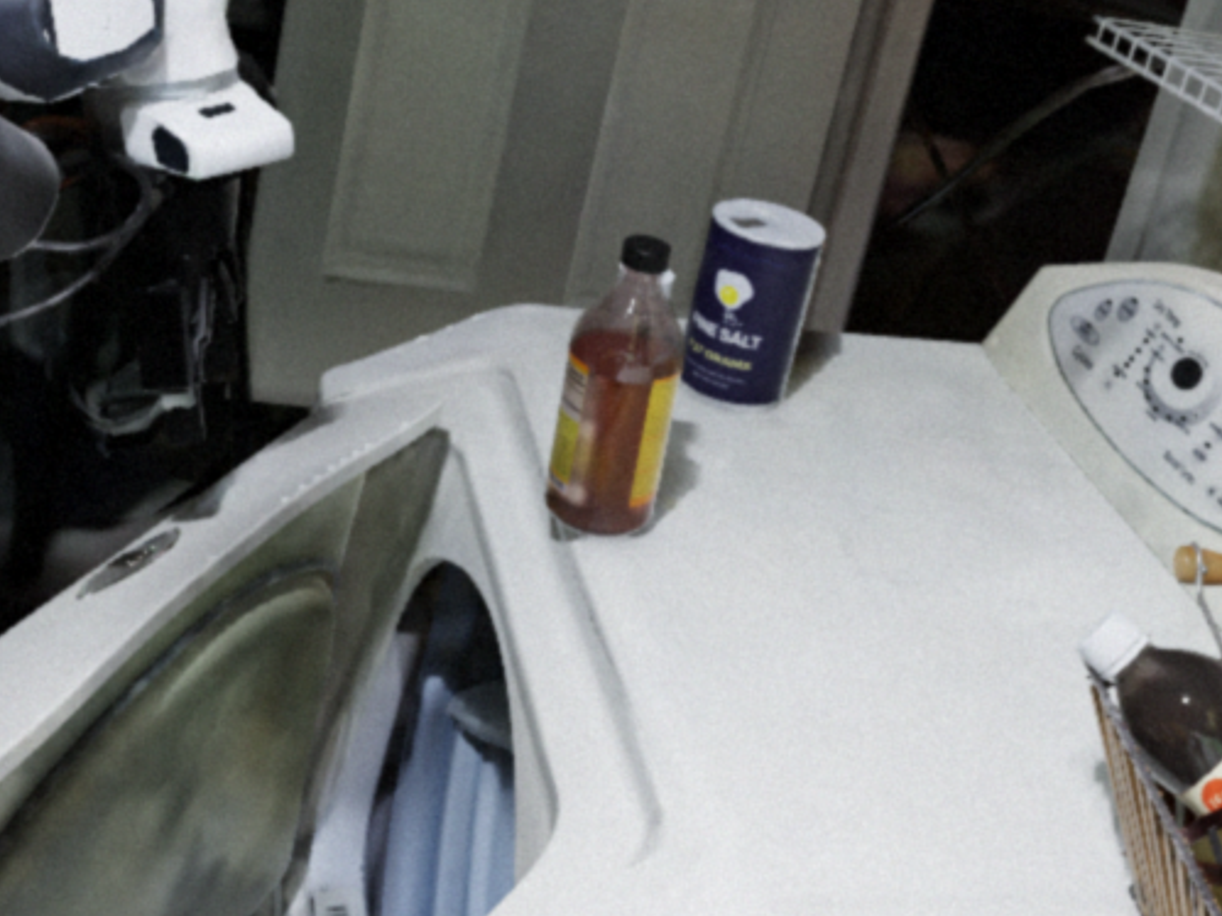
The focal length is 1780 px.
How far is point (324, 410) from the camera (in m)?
1.307
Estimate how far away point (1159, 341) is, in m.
1.358
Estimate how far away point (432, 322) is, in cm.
266.6
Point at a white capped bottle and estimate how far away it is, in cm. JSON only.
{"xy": [1188, 694], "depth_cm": 85.0}
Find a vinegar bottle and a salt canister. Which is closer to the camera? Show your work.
Vinegar bottle: at (633, 361), depth ≈ 105.3 cm
Salt canister: at (770, 295), depth ≈ 128.0 cm
Depths: 105.3 < 128.0
Answer: vinegar bottle
